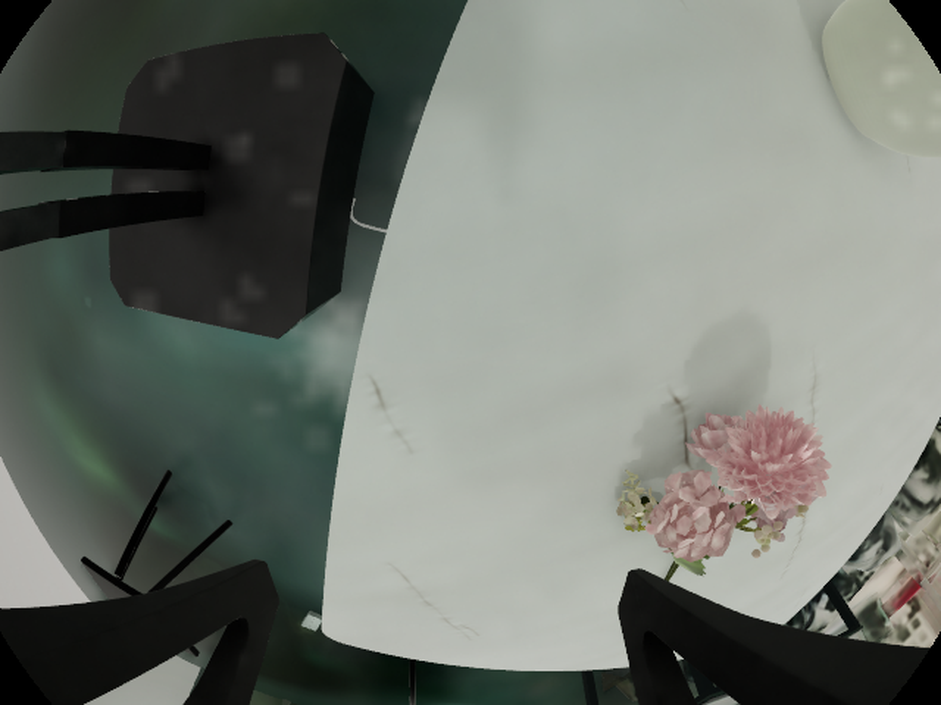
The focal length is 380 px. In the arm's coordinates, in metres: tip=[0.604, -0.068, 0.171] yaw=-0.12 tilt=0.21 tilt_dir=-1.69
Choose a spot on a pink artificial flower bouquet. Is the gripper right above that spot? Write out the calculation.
Pink artificial flower bouquet: at (782, 461)
Where the gripper would land: (458, 376)
Offset right in the image ≈ 0.153 m
Offset up in the image ≈ -0.019 m
Image right, in the arm's axes = (cos(yaw), sin(yaw)) = (cos(-0.12), sin(-0.12)) = (0.993, -0.120)
Image up, in the arm's axes = (-sin(yaw), cos(yaw)) = (0.120, 0.993)
Move = offset right · image right + offset up · image up = 0.153 · (0.993, -0.120) + (-0.019) · (0.120, 0.993) = (0.150, -0.037) m
Goal = tip + move = (0.604, -0.068) + (0.150, -0.037) = (0.754, -0.105) m
Distance to move = √(0.150² + (-0.037)²) = 0.154 m
Lined up (within 0.02 m)? 0.154 ≥ 0.02, so no
